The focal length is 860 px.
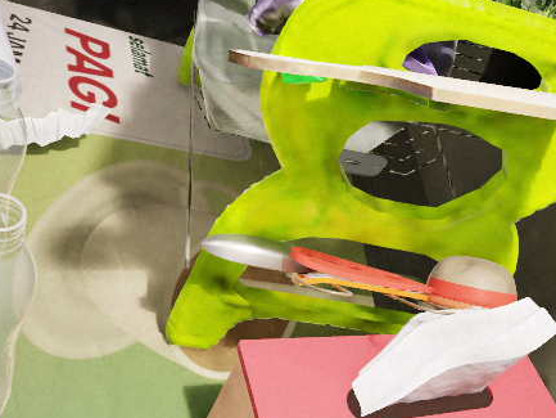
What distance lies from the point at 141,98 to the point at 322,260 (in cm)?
44.6

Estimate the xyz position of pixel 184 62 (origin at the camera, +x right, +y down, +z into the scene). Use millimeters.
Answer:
(-113, -178, 1061)

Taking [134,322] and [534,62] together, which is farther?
[134,322]

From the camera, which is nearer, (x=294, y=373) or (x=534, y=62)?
(x=534, y=62)

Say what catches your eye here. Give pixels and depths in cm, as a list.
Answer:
- red-handled utensil [261,256]: 68.5 cm
- tissue [480,346]: 61.4 cm

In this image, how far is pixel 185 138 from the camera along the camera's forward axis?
101.4cm

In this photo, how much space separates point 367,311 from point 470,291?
0.143 metres

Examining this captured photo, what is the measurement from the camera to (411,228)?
708 millimetres

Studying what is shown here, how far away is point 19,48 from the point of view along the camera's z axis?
1033mm

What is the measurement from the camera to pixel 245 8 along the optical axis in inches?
37.38

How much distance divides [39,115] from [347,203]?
42.9 cm

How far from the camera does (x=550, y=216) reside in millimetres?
1104

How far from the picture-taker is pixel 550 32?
0.579 m

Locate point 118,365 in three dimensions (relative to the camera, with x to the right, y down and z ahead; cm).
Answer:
(-13.6, 13.4, 76.0)

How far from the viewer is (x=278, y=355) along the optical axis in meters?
0.661

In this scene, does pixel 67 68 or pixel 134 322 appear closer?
pixel 134 322

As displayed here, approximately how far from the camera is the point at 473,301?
2.180 ft

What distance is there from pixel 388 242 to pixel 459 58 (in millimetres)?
831
